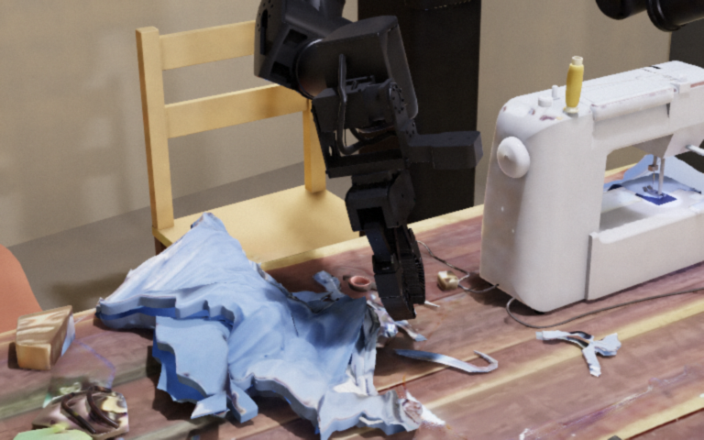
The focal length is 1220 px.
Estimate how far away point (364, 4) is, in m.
2.04
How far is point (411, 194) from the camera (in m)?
1.40
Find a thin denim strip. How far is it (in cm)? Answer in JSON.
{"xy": [445, 361], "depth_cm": 143.3}
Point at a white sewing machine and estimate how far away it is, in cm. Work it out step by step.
Position in the image: (561, 160)
Endpoints: (591, 79), (591, 299)
Span in pixels = 299 - 79 = 220 px
True span ≈ 28.1 cm
Distance from the camera = focal length · true span / span in pixels = 1220 · 28.1 / 220 = 155.8 cm
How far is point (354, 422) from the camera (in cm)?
130.3
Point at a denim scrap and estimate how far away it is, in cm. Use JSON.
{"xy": [595, 346], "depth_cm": 145.3}
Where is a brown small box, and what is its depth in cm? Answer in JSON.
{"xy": [38, 336], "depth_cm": 143.7}
